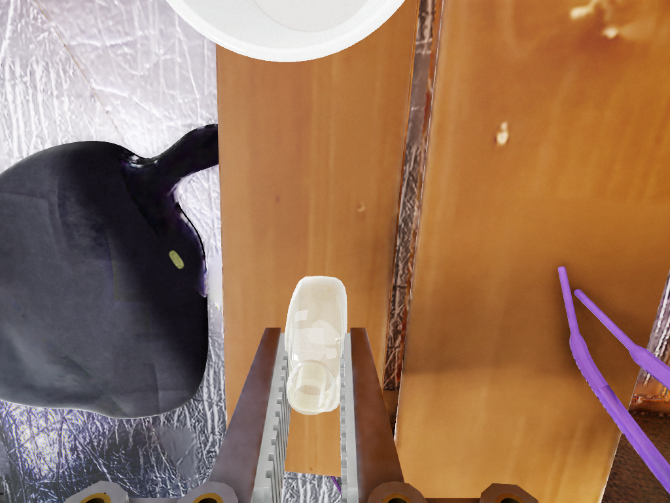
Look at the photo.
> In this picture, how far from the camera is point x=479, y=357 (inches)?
Close to 5.9 inches.
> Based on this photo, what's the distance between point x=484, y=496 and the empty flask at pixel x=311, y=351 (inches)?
It comes to 2.3 inches.
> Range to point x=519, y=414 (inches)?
6.2 inches, roughly.
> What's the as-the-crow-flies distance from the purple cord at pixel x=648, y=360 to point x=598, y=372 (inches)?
~0.5 inches
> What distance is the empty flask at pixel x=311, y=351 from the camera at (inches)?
That's 5.2 inches.
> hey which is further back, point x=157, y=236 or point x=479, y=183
Point x=157, y=236 is the farther one.
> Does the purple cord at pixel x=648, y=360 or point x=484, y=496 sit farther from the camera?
The purple cord at pixel x=648, y=360 is farther.
